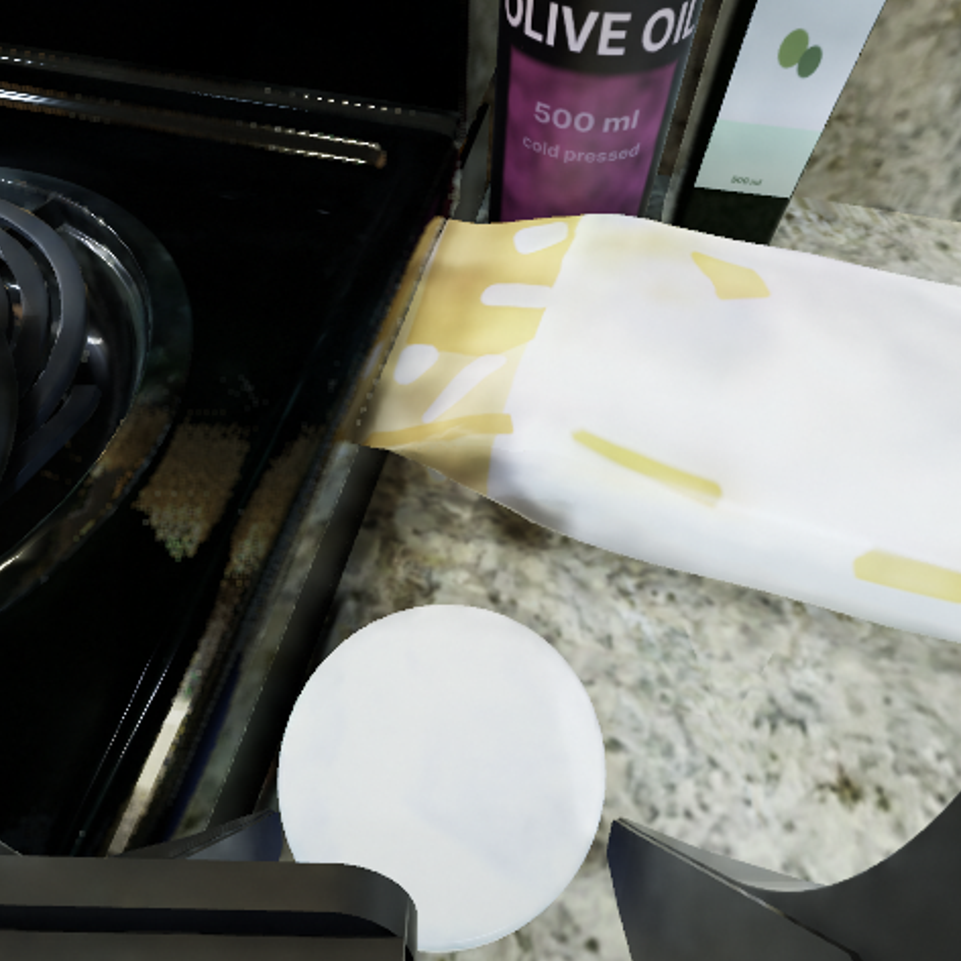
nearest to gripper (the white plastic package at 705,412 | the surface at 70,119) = white plastic package
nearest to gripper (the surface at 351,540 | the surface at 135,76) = surface at 351,540
